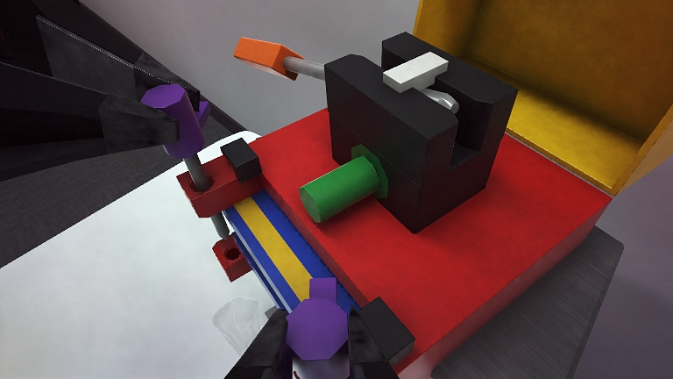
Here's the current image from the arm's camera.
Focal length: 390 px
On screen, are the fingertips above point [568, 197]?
No.
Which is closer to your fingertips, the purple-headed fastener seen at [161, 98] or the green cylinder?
I'd say the green cylinder.
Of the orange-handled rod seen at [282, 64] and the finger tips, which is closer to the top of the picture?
The orange-handled rod seen at [282, 64] is nearer the top of the picture than the finger tips.
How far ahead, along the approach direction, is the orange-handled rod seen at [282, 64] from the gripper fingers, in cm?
About 16.9 centimetres, forward only.
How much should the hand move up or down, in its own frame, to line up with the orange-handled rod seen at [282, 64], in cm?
It's 4.0 centimetres up.
